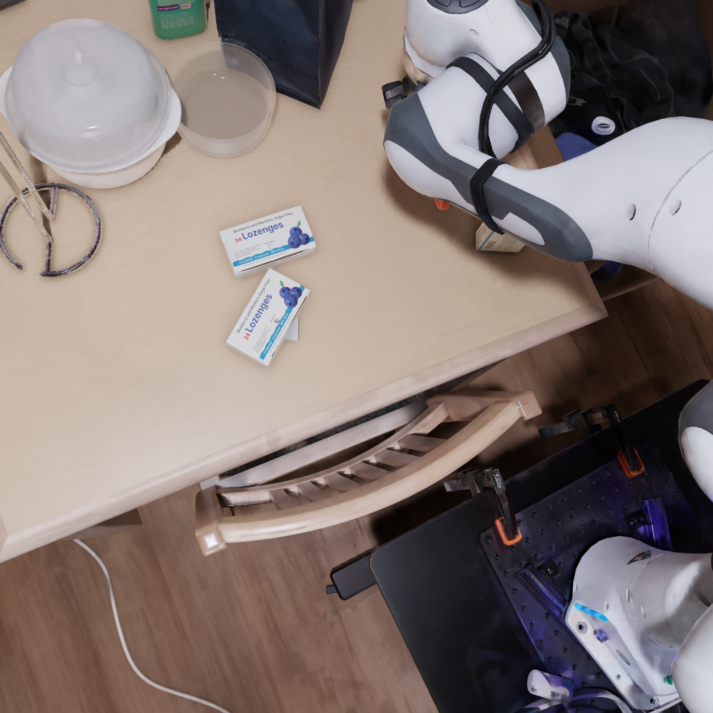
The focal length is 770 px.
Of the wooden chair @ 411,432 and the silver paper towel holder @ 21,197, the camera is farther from the wooden chair.
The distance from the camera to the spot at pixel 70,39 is 0.966 m.
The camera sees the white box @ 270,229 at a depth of 1.074 m.
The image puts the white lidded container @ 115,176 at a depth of 1.039 m.
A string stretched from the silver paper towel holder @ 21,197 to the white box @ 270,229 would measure 0.321 m.
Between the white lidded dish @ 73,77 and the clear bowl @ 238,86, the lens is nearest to the white lidded dish.
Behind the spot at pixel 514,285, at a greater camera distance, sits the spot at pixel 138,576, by 0.580 m.
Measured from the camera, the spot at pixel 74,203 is 1.076 m away.
